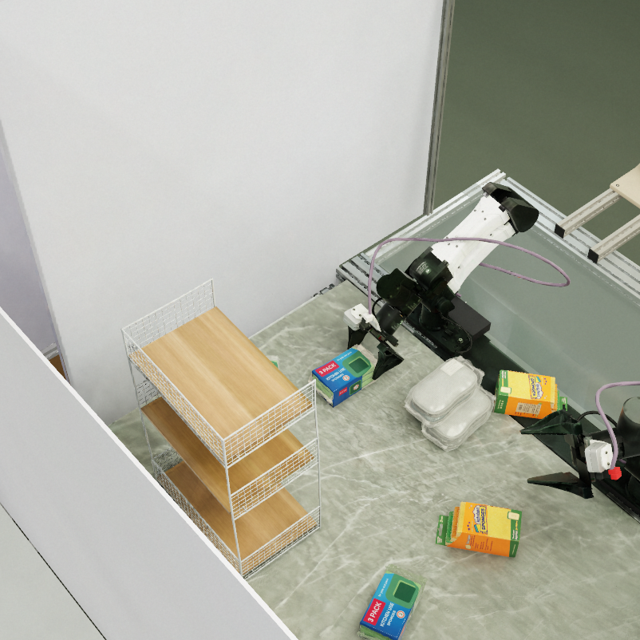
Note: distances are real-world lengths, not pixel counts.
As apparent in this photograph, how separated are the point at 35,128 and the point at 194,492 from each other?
0.812 m

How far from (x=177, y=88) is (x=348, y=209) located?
2.264 ft

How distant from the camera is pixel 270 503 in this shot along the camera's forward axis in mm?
2126

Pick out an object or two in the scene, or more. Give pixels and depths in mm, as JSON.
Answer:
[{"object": "cleaning sponge pack", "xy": [492, 536], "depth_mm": 2021}, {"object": "grey wrapped pack", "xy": [443, 436], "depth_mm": 2195}, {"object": "shelf", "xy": [212, 424], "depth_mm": 1768}]

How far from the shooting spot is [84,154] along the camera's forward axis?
5.995 feet

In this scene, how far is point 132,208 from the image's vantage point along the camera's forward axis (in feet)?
6.516

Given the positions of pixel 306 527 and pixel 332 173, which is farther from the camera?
pixel 332 173

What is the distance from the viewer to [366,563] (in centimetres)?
205.4

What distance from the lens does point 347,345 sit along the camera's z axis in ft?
7.962

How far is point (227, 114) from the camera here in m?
2.016

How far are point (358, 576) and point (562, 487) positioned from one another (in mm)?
452

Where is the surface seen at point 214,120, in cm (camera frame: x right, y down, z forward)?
(-20.0, -37.8, 199.9)

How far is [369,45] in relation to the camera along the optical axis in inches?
86.10

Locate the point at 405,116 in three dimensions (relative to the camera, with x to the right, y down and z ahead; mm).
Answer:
(197, -467, 2420)

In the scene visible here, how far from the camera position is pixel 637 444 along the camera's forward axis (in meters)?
1.822

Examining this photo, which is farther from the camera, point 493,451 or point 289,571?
point 493,451

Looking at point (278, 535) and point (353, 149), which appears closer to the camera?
point (278, 535)

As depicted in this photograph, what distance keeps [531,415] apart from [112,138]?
1.070 meters
